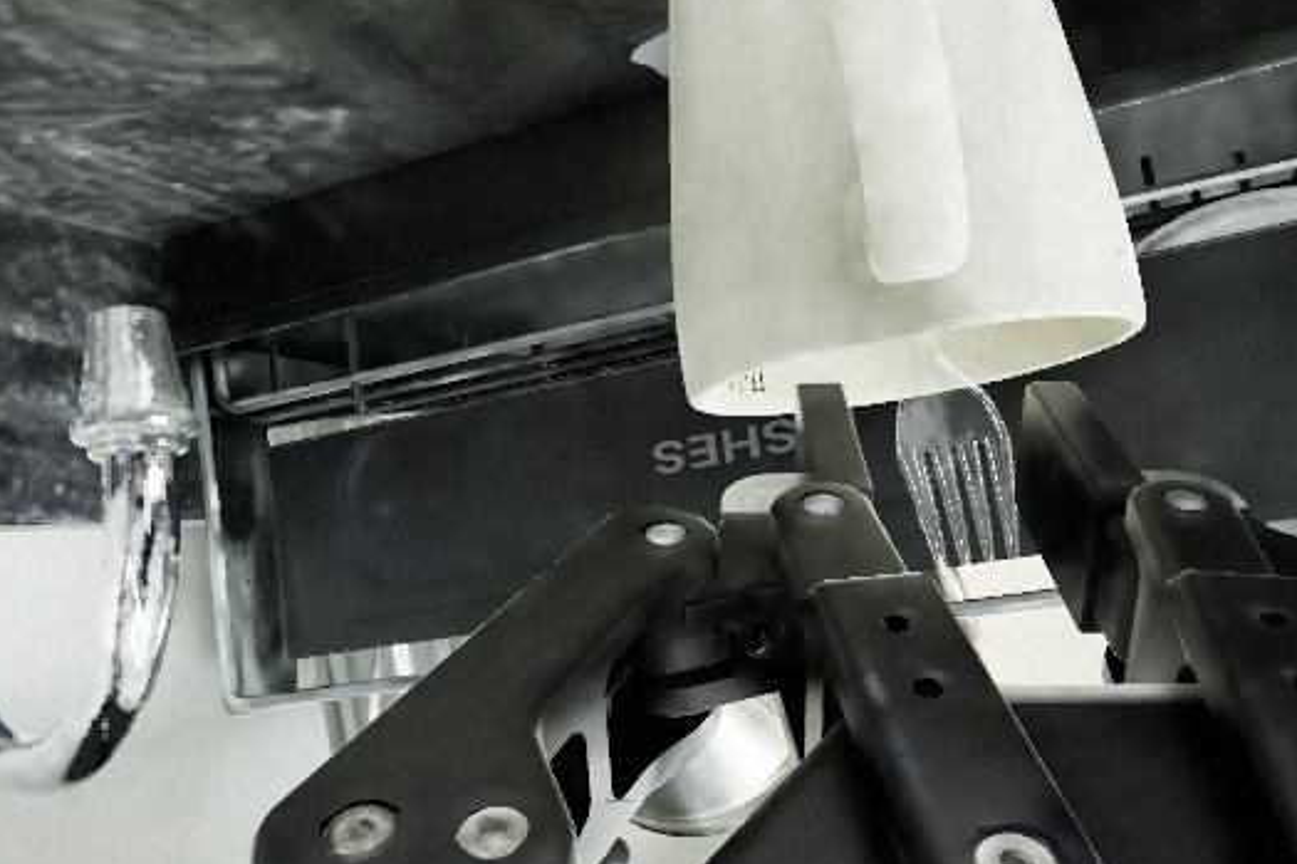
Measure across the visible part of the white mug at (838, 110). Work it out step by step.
True size ≈ 7.6 cm
Edges: (671, 129), (1081, 85)
Size in the image = √((1081 - 671)² + (129 - 85)²) = 412 px
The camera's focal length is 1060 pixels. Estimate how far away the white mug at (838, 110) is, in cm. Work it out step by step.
Depth = focal length × true size / size in the image = 1060 × 7.6 / 412 = 19.6 cm
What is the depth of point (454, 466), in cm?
33.2
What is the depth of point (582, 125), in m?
0.322
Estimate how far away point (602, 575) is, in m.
0.110
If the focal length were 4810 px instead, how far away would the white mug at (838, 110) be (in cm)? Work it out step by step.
Depth = focal length × true size / size in the image = 4810 × 7.6 / 412 = 88.7 cm
